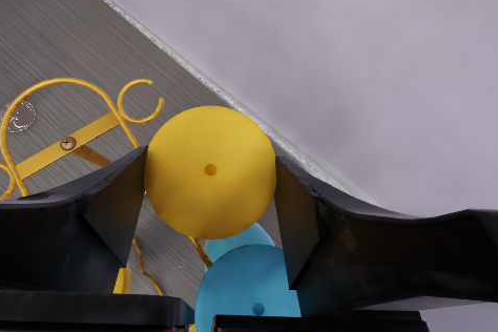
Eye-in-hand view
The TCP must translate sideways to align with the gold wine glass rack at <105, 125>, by 8 cm left.
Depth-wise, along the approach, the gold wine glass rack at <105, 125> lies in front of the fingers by 3 cm.
